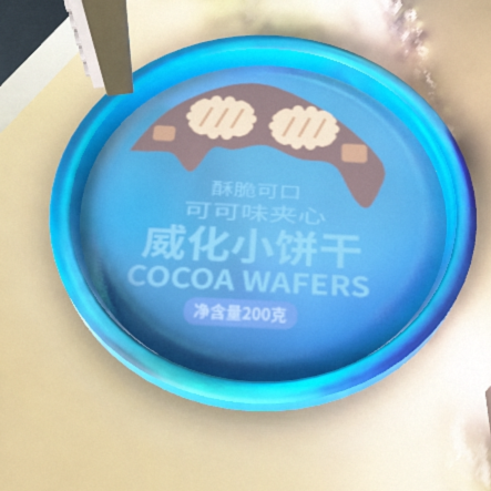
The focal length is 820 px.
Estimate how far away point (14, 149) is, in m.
0.240
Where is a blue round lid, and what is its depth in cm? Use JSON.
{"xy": [247, 190], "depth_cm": 23.0}
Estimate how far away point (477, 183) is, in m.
0.241
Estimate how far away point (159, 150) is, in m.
0.235
